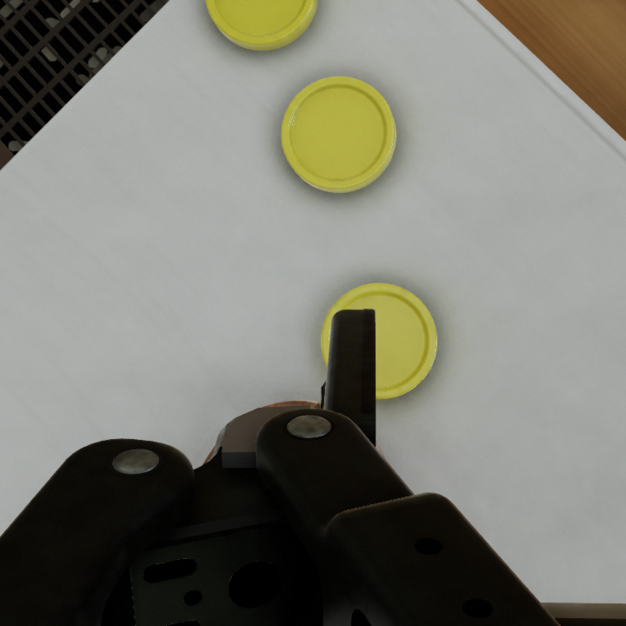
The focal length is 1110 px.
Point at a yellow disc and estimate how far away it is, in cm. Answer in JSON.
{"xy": [356, 134], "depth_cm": 31.1}
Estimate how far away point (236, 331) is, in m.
0.317
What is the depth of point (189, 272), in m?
0.320
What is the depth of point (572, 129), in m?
0.311
